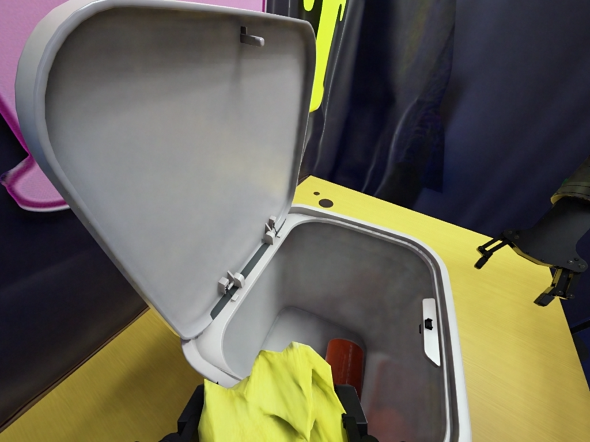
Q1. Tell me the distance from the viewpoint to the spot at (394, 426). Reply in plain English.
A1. It's 23 cm away.

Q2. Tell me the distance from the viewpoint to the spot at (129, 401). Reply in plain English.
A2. It's 36 cm away.

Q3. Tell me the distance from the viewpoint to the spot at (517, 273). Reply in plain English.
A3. It's 58 cm away.

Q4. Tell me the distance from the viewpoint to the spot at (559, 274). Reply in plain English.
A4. It's 29 cm away.

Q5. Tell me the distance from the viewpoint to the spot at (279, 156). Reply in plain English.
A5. It's 21 cm away.

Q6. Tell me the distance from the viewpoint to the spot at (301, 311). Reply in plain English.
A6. It's 48 cm away.

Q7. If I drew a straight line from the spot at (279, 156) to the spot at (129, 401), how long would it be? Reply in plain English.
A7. Estimated: 48 cm.

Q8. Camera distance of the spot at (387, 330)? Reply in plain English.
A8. Its depth is about 34 cm.

